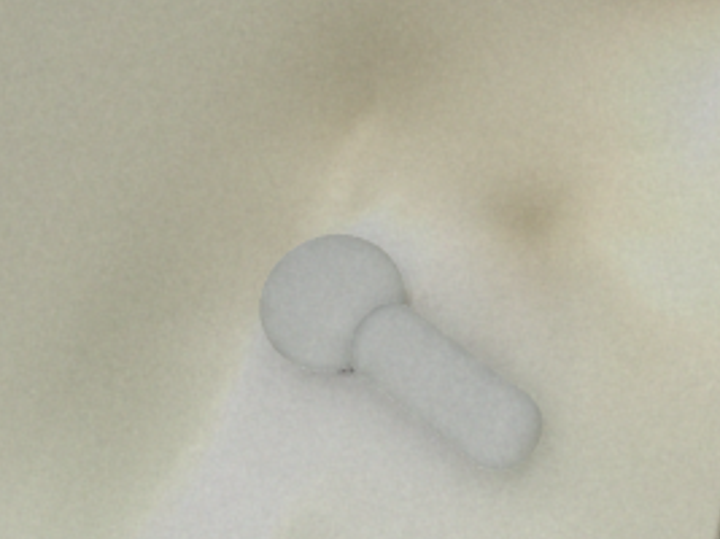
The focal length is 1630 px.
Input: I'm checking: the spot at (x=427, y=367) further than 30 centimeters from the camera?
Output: yes
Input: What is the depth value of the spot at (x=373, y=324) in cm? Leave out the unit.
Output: 64.0
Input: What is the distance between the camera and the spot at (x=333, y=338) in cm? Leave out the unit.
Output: 64.5
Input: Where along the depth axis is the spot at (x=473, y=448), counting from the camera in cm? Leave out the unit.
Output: 61.3
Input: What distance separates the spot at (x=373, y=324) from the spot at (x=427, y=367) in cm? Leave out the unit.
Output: 3.0
